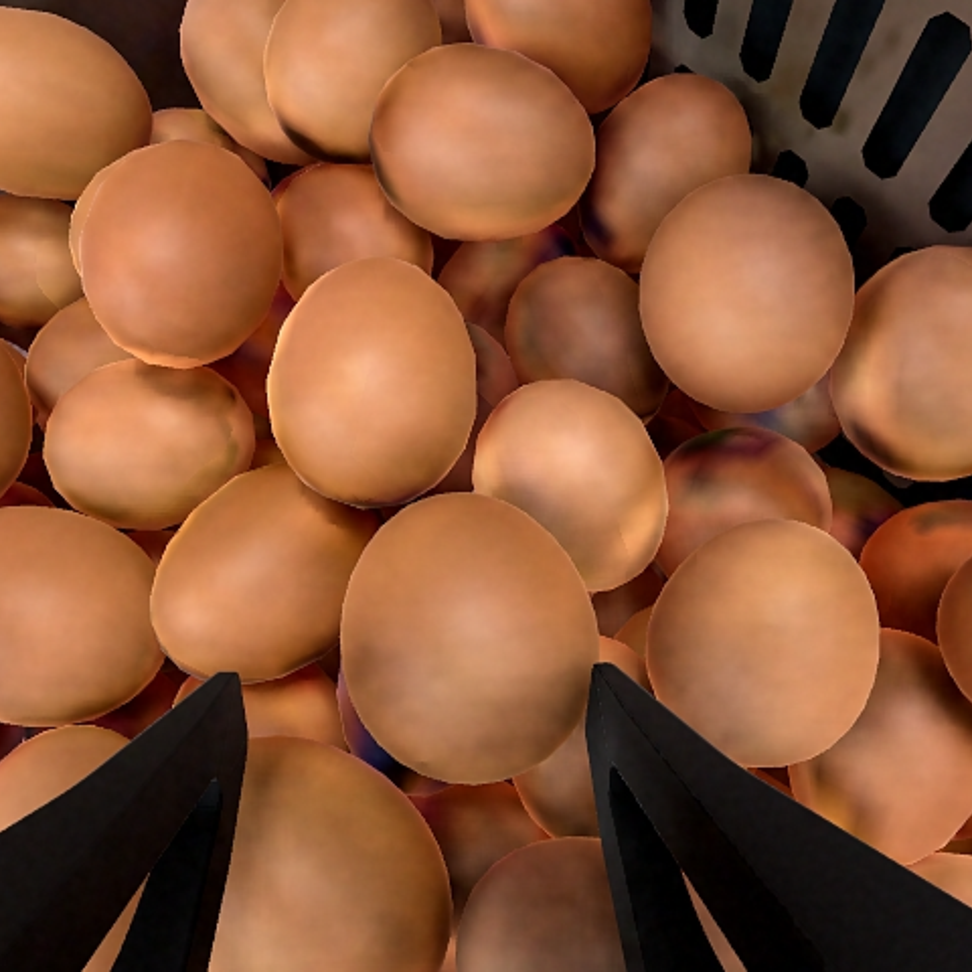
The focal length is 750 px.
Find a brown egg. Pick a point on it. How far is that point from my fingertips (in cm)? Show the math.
Where the fingertips would meet: at (419, 699), depth ≈ 11.3 cm
Brown egg: at (436, 630), depth ≈ 10.7 cm
Forward = object depth - fingertip depth = 10.7 - 11.3 = -0.6 cm
Right of the fingertips ≈ 0.3 cm
Down from the fingertips ≈ -1.1 cm
Total distance = √(forward² + right² + down²) = √((-0.6)² + 0.3² + (-1.1)²) = 1.3 cm
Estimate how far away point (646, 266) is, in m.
0.157
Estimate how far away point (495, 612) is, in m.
0.108
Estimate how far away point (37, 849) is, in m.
0.064
